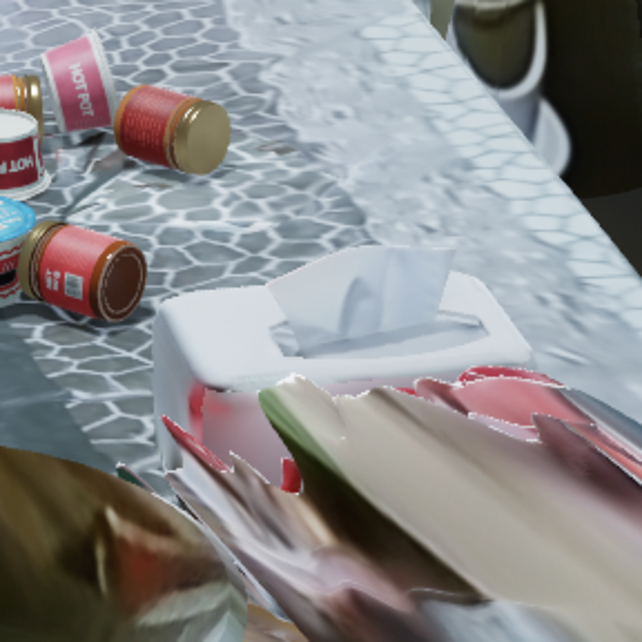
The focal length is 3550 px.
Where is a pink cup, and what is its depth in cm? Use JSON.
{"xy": [72, 67], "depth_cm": 232.9}
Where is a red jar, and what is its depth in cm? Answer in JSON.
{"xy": [61, 281], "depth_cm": 206.6}
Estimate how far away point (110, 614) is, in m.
1.708
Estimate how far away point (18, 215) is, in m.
2.108
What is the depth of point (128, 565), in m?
1.716
